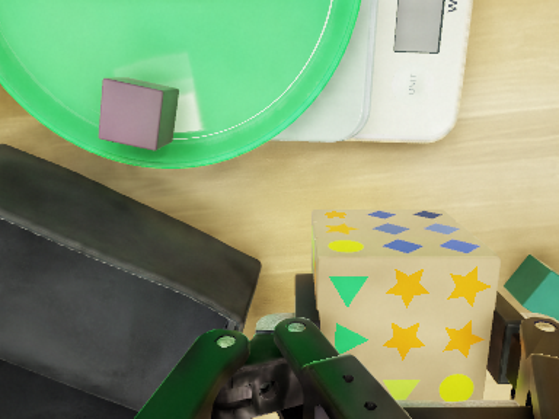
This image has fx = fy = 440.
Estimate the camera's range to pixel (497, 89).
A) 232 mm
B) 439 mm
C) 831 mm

A)

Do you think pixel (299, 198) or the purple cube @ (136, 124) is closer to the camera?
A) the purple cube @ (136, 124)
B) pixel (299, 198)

A)

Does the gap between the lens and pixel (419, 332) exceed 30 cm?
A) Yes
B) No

B)

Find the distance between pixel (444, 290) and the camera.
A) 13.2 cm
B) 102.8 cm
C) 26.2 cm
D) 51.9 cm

A)

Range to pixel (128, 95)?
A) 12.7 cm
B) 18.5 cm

B)

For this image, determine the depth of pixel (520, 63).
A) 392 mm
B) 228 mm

B)

